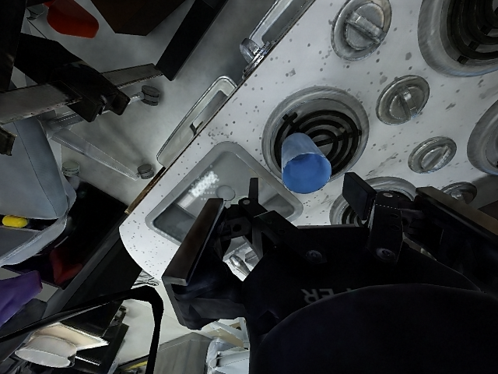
I need to move sideways to line up with the blue cup near (306, 171), and the move is 0.023 m right.
The along-axis distance from the fingertips to the blue cup near (306, 171) works out to 0.062 m.
The lateral move that lines the hand up with the surface at (355, 31) is 0.054 m right.
Depth aside, aligning with the faucet handle near (237, 262) needs a move of 0.070 m left and 0.229 m down.
The straight-line distance between the gripper tips and the stove knob near (426, 161) is 0.210 m.
Depth-wise, along the approach, the faucet handle near (237, 262) lies in front of the fingers by 0.112 m.
